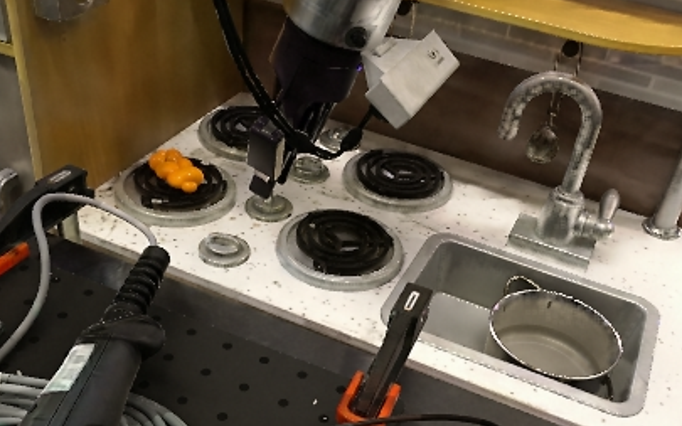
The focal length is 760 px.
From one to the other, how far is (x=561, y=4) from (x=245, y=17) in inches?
17.38

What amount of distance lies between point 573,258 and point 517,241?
0.062 meters

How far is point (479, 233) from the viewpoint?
86.2 centimetres

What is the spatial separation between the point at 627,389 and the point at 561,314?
0.131m

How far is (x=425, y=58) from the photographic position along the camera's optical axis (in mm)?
644

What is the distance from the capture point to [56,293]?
0.480m

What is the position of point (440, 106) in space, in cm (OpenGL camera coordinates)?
(12.6, 13.3, -98.0)

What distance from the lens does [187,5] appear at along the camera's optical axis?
0.915 metres

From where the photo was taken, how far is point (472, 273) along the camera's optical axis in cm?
84.4

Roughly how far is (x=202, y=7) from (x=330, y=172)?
9.85 inches

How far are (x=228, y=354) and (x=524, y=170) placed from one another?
2.019 ft

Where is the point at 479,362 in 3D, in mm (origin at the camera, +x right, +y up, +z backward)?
(126, -137, -681)

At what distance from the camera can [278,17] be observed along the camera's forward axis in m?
1.021

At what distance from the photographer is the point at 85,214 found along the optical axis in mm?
812

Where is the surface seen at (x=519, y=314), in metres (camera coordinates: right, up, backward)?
(0.190, -0.108, -0.801)

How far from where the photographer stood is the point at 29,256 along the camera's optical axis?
0.526m

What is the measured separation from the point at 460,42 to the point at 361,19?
342mm

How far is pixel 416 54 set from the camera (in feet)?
2.089
